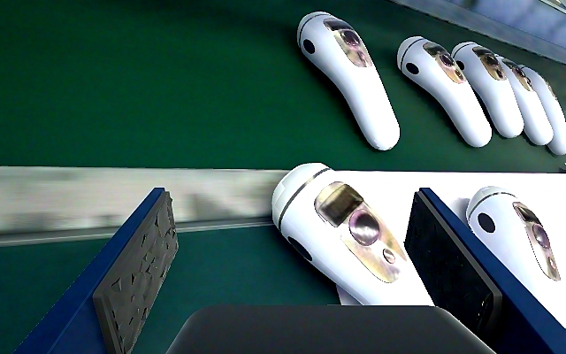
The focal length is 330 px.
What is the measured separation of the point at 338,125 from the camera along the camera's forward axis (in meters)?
0.376

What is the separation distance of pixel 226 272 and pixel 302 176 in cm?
8.6

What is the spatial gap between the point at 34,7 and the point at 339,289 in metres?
0.345

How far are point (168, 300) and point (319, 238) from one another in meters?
0.103

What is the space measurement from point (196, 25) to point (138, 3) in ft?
0.196

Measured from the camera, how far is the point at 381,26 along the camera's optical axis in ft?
1.894

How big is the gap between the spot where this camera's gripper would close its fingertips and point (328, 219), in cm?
10.1

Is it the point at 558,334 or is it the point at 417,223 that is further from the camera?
the point at 417,223

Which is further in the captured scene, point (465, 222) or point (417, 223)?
point (465, 222)

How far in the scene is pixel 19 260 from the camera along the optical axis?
0.606 ft

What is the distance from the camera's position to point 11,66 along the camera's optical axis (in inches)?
9.66

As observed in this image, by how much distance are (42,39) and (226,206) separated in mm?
203

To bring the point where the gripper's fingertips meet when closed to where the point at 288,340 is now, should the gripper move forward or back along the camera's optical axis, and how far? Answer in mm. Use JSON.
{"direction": "back", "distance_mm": 103}

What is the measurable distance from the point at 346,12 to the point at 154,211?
53.8 centimetres

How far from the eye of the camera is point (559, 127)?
0.578 metres

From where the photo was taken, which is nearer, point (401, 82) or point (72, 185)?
point (72, 185)

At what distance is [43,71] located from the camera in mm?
255

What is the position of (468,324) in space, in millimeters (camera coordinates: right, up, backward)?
(47, -37, -85)

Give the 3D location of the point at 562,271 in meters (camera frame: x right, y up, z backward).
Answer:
(0.339, -0.115, -0.405)

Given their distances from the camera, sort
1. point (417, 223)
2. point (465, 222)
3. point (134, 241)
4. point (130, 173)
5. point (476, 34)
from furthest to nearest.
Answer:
1. point (476, 34)
2. point (465, 222)
3. point (130, 173)
4. point (417, 223)
5. point (134, 241)

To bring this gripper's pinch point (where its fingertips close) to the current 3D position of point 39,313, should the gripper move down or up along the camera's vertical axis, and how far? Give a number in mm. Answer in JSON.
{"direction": "down", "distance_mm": 56}

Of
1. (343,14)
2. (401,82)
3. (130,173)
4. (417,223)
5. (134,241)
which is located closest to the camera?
(134,241)

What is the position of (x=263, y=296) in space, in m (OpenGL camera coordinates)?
(-0.014, -0.083, -0.233)

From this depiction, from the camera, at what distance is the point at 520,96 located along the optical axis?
1.875 feet

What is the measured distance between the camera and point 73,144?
0.234m

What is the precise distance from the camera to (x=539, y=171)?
1.765 ft

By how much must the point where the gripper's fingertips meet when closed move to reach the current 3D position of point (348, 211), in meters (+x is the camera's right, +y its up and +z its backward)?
(0.042, -0.008, -0.102)
